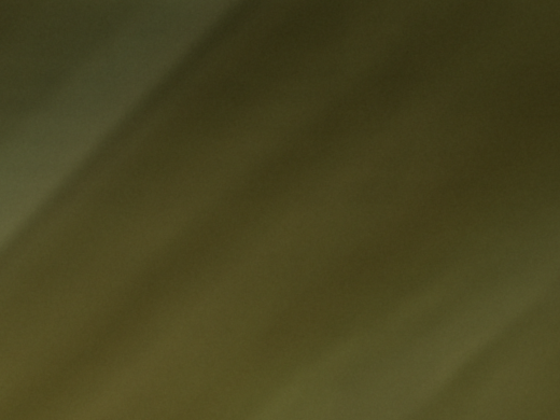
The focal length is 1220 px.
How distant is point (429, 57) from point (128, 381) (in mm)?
62

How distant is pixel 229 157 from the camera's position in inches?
6.51

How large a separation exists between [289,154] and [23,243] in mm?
38

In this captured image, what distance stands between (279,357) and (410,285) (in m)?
0.021

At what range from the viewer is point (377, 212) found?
170 millimetres

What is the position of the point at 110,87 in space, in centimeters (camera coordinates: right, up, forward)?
(-2.2, 1.6, 16.1)

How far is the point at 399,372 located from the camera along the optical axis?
6.98 inches

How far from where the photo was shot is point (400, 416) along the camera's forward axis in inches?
7.07

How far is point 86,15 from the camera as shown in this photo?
0.517 feet

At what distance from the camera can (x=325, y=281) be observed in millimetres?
172

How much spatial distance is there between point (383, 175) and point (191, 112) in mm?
28

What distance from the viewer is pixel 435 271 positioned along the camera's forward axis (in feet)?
0.569

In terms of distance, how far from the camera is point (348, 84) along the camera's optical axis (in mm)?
164

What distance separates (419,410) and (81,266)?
0.176ft

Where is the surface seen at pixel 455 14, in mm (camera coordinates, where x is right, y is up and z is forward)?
(23, 25, 163)

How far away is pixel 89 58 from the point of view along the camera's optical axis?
0.523 feet

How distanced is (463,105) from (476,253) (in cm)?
2.1

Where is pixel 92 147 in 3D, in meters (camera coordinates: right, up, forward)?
(-0.025, 0.008, 0.163)
